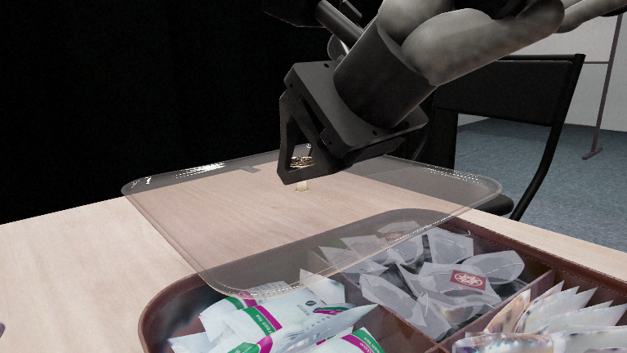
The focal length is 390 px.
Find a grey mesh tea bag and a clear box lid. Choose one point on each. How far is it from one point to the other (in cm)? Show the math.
Grey mesh tea bag: pixel (407, 308), depth ≈ 23.4 cm
Clear box lid: pixel (225, 230), depth ≈ 26.2 cm
Offset across the image ≈ 12.3 cm
Depth offset = 26.2 - 23.4 = 2.8 cm
Total distance = √(offset across the image² + depth offset²) = √(12.3² + 2.8²) = 12.6 cm
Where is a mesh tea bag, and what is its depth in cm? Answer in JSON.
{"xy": [495, 270], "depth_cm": 26.5}
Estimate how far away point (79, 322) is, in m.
0.310
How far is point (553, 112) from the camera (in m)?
0.950
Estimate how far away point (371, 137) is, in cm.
24.2
